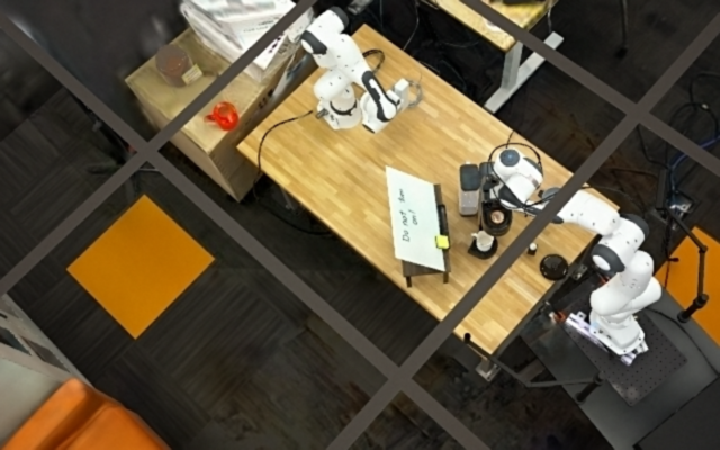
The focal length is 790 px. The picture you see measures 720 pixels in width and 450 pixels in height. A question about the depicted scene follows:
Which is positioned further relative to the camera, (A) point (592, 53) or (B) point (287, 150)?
(A) point (592, 53)

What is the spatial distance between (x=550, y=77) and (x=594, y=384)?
2352 millimetres

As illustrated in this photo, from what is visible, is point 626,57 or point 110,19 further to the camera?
point 626,57

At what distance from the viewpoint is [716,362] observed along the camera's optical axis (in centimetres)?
315.9

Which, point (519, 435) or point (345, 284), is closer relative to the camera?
point (519, 435)

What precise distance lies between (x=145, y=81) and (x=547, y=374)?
2470 millimetres

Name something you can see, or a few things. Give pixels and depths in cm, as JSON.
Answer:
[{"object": "red round container", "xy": [226, 110], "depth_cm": 378.8}, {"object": "black pot lid", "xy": [558, 270], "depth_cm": 341.4}, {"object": "white sign board", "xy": [412, 210], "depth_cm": 323.9}, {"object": "dark brown small stool", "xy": [420, 269], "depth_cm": 328.8}, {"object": "drip tray", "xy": [489, 253], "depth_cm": 345.9}]

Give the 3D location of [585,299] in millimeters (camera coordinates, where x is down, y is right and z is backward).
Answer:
(310, 935, -3290)

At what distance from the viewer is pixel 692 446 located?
2970 millimetres

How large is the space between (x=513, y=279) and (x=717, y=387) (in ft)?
2.936

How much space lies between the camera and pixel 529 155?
364.4 cm

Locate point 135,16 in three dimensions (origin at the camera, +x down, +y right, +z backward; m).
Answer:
(-0.988, -1.063, -3.761)

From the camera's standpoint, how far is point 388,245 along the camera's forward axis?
139.77 inches

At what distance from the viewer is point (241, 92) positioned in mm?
3824

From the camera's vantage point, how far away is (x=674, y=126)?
4.430m

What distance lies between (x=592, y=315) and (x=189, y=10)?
94.33 inches

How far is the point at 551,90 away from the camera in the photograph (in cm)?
458.8

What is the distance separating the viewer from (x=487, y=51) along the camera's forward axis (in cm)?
472.6
